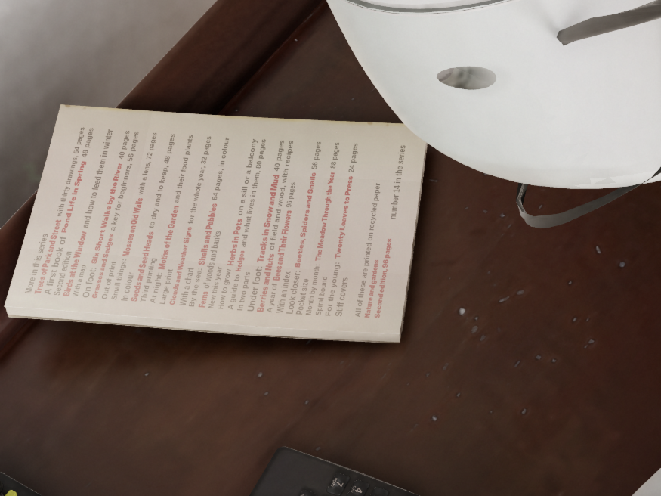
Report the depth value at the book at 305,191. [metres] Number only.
1.048
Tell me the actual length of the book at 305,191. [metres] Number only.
0.187
